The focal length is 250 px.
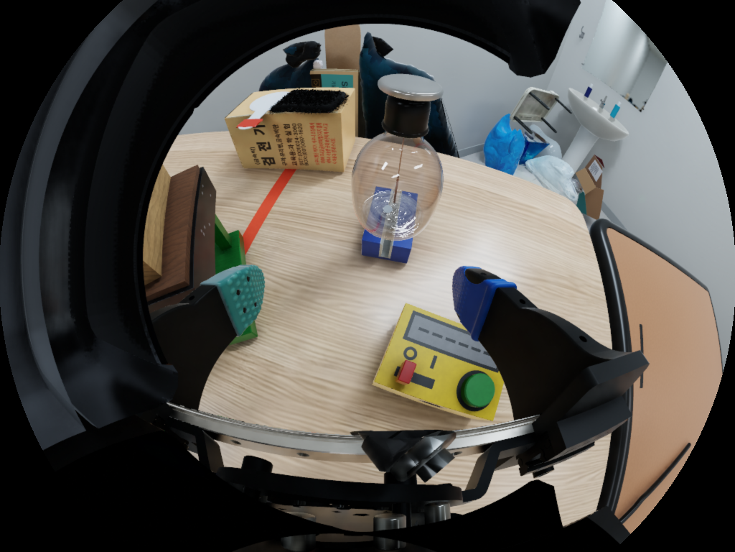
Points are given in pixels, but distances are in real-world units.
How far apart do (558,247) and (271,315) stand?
397mm

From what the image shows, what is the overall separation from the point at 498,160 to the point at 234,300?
1820 millimetres

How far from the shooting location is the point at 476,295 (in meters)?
0.10

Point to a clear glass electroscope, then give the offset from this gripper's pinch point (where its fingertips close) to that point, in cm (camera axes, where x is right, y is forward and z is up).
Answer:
(382, 186), offset (1.7, 7.0, 7.1)

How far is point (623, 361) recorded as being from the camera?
3.6cm

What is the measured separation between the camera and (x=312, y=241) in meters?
0.29

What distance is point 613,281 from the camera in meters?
0.27

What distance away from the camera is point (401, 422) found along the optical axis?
204mm

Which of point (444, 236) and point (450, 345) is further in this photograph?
point (444, 236)

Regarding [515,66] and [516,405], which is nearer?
[515,66]

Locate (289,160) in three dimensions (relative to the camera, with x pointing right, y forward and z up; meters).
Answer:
(-0.115, 0.337, 0.170)

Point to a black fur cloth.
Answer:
(308, 99)

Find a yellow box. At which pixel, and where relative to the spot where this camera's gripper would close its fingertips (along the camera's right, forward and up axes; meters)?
[462,372], offset (0.081, 0.059, -0.077)

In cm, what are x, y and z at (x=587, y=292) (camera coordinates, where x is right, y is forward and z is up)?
(31.7, 26.9, -2.4)

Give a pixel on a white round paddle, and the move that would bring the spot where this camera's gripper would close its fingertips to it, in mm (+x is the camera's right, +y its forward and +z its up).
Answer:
(260, 111), offset (-136, 143, 218)

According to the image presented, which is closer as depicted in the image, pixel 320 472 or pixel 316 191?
pixel 320 472

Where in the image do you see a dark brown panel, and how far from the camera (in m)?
(180,274), 0.128 m

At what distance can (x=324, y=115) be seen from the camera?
0.27 metres

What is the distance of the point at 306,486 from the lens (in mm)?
27

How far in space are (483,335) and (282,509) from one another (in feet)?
0.32

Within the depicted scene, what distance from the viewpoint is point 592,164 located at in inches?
40.14

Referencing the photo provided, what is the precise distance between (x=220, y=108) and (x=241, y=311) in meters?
0.85
